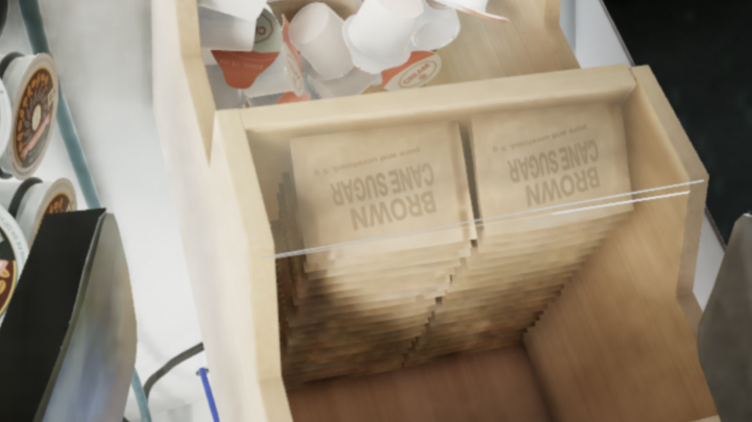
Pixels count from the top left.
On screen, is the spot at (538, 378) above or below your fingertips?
below
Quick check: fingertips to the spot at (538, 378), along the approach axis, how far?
22.1 cm
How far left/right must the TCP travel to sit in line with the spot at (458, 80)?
right: 5.1 cm
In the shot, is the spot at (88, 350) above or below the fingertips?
below
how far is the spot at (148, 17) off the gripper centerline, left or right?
left: 10.8 cm
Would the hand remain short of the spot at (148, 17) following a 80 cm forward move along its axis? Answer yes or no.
no
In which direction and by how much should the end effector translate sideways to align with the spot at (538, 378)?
right: 8.7 cm
